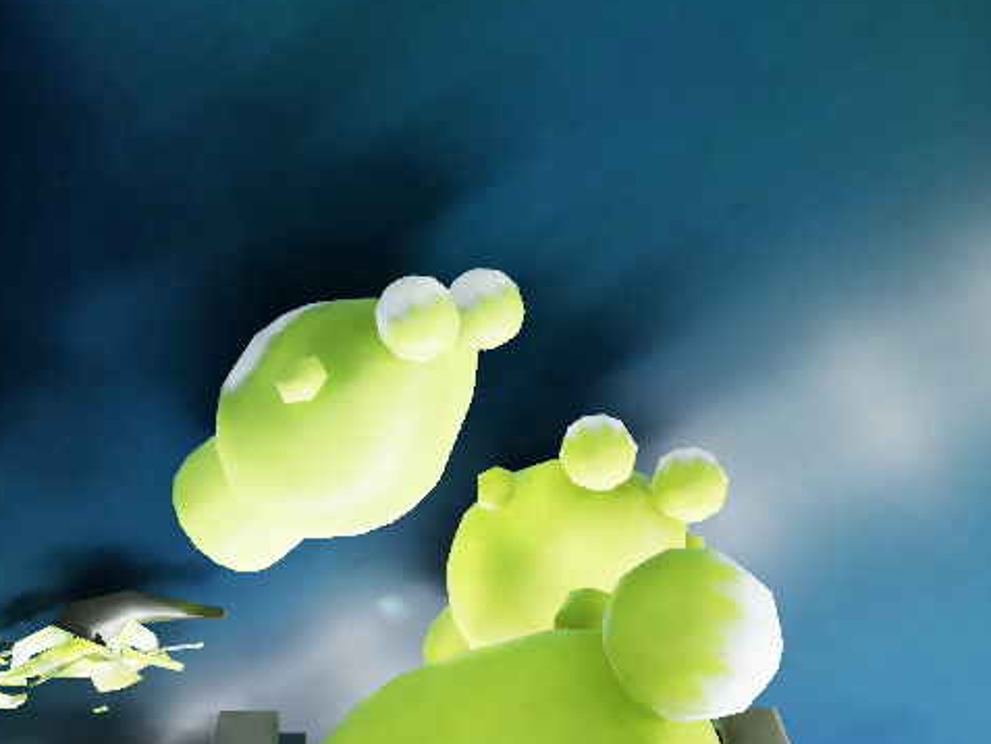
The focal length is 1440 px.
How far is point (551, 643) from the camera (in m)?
0.093
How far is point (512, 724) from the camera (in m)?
0.088
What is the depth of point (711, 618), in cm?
8.3
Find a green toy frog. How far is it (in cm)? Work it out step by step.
Position in the image: (323, 439)
Opposite edges: (242, 355), (446, 463)
Apparent size = √((446 − 242)² + (463 − 355)²) = 231 px
Physical size ≈ 3.1 cm
Depth = focal length × physical size ÷ apparent size = 1440 × 3.1 ÷ 231 = 19.3 cm
